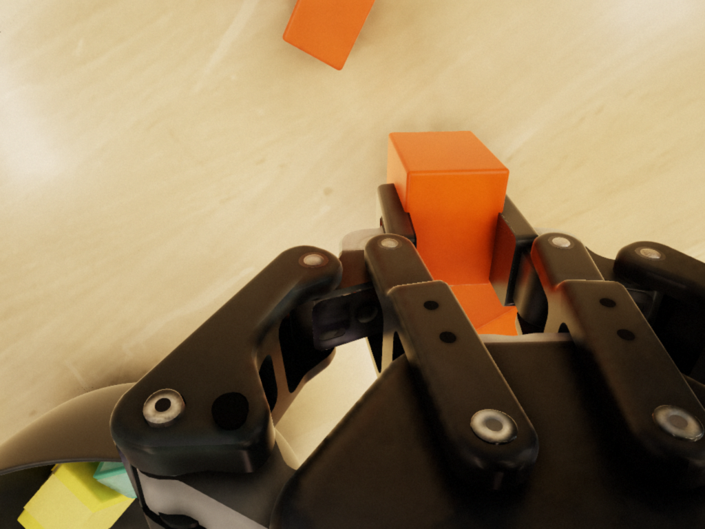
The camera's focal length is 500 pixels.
is the orange block @ (469, 187) more distant from the lens than pixel (46, 187)
no
is pixel (560, 89) more distant from the lens than pixel (49, 355)
no
is pixel (236, 255) more distant from the lens than pixel (403, 74)
yes
Give an estimate of the distance between the orange block @ (469, 187) and pixel (236, 255). Measure in centimeters.
around 11.2 cm
How far is pixel (27, 463) from where the picture was taken (centimeters)?
around 17.4 cm
